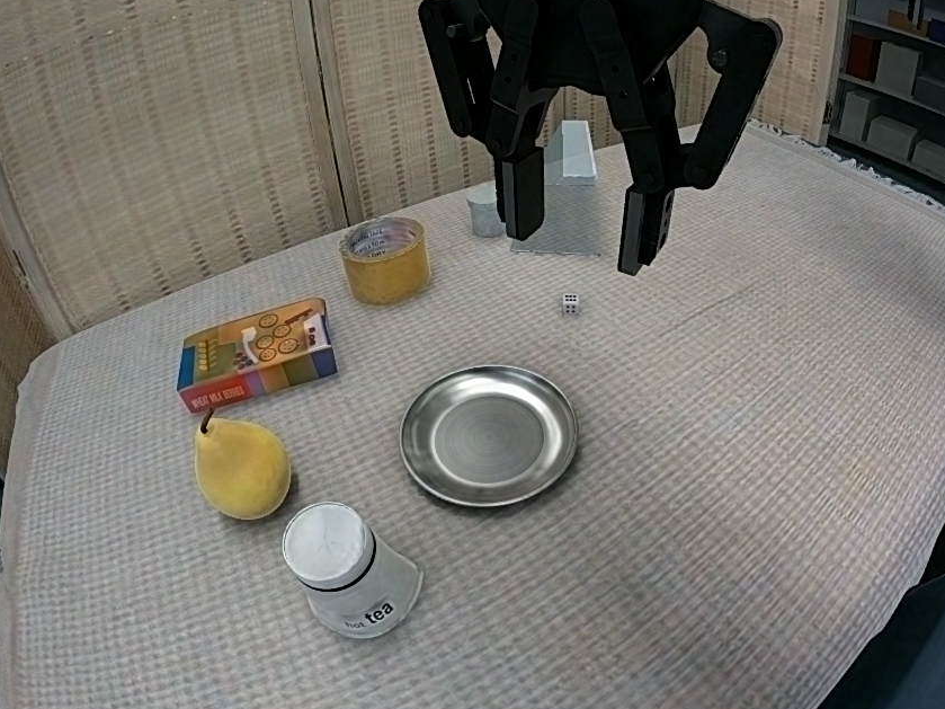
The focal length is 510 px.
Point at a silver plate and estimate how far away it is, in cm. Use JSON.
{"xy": [461, 449], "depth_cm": 37.4}
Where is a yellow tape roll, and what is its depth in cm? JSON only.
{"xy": [372, 274], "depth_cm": 50.1}
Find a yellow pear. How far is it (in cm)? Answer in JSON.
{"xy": [238, 467], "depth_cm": 28.6}
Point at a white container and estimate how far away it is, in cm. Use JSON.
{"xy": [385, 590], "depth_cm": 25.1}
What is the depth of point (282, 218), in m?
0.693
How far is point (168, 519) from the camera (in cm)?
30.7
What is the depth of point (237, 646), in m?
0.235
